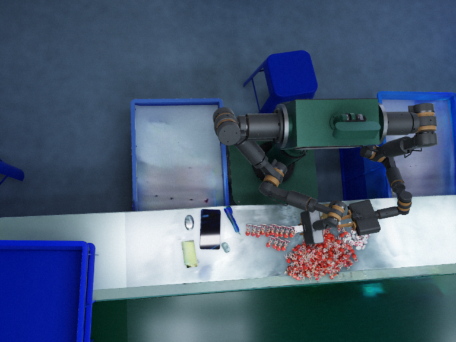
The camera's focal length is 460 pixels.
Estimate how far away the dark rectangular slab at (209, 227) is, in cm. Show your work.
True size: about 17.4 cm
Edges: (209, 249), (210, 209)
Size in pixels = sqrt((210 - 209)^2 + (249 - 209)^2) = 40 px
Depth = focal length * true size / size in pixels = 460 * 17.4 / 40 = 200.1 cm
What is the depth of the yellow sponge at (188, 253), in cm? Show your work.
True size: about 11.1 cm
Edges: (187, 241), (191, 267)
Size in pixels = sqrt((191 - 187)^2 + (267 - 241)^2) = 26 px
Depth = focal length * true size / size in pixels = 460 * 11.1 / 26 = 196.4 cm
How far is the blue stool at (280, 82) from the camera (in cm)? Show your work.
True size: about 27.2 cm
Edges: (271, 54), (287, 101)
Size in pixels = sqrt((287 - 271)^2 + (101 - 54)^2) = 50 px
Depth = focal length * true size / size in pixels = 460 * 27.2 / 50 = 250.2 cm
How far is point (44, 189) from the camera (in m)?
2.681
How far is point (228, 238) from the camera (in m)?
2.022
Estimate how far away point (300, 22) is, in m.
3.132
